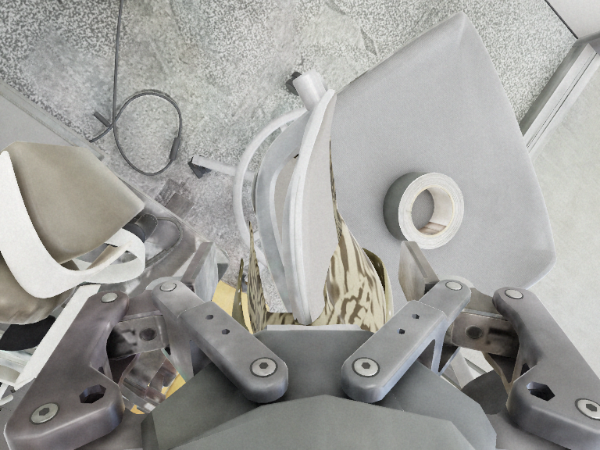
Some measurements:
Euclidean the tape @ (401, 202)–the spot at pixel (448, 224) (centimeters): 9.6
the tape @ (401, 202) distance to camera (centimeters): 61.0
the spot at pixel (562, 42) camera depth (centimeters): 161.4
